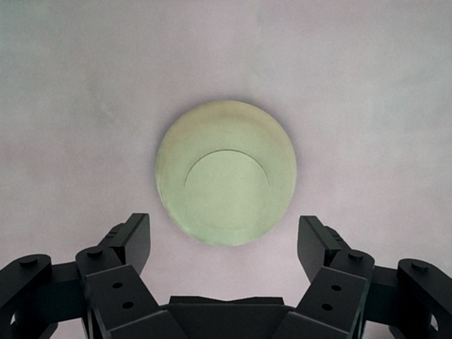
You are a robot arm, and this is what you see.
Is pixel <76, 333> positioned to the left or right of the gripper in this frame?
left
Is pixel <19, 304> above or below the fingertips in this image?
below
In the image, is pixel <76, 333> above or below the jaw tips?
below
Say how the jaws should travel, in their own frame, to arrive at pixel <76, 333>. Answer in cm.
13.9 left; 15.2 down; 11.2 forward
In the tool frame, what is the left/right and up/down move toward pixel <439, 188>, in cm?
18.3 right; 1.1 down
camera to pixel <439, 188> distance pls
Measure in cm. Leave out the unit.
26.4
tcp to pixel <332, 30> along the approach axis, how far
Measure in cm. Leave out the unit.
11.0
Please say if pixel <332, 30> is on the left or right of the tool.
right
